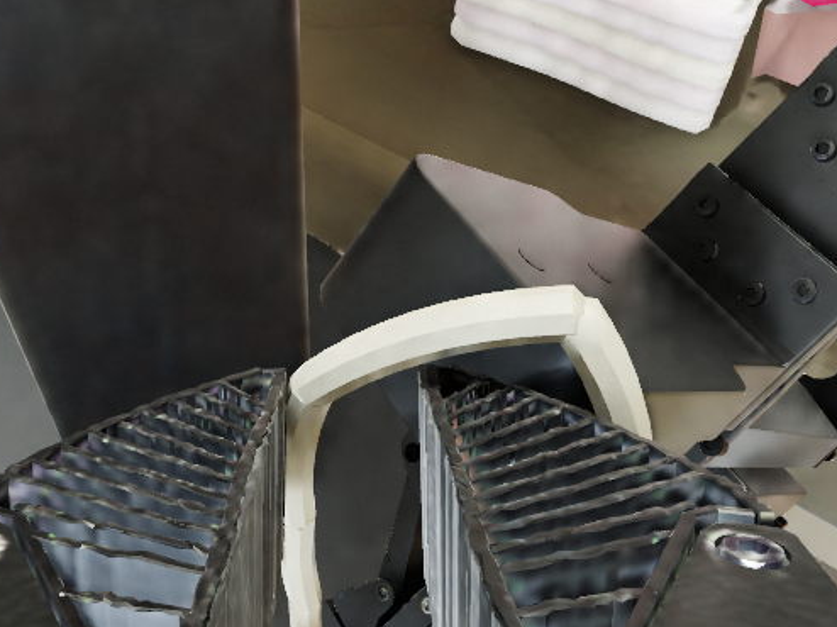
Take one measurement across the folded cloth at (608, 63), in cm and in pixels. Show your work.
True size ≈ 25.1 cm
Edge pixels: (454, 10), (719, 101)
Size in pixels = sqrt((719 - 454)^2 + (101 - 10)^2) = 280 px
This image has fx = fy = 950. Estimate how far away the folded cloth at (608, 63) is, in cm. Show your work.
Depth = focal length * true size / size in pixels = 950 * 25.1 / 280 = 85.2 cm
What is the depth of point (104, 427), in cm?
10.0
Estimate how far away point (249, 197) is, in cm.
43.3
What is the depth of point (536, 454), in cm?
9.6
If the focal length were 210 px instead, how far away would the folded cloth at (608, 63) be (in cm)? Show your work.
Depth = focal length * true size / size in pixels = 210 * 25.1 / 280 = 18.8 cm
